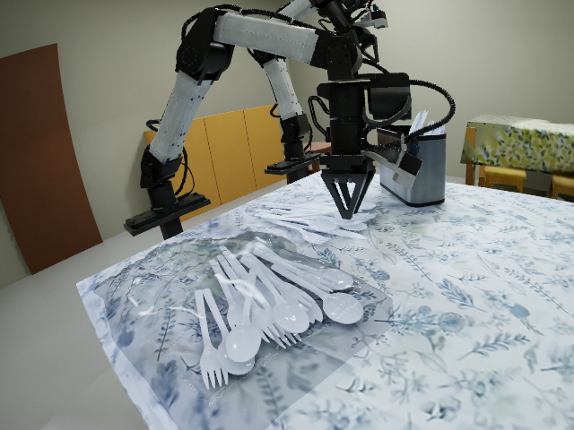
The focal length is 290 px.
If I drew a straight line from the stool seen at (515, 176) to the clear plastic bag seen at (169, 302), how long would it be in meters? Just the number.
1.983
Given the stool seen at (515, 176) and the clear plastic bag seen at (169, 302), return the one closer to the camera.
clear plastic bag
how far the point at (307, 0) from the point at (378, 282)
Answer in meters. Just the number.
0.766
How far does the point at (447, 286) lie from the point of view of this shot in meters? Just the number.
0.290
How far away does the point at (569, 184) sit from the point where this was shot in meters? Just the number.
1.195
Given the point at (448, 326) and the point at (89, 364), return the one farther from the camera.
point at (89, 364)
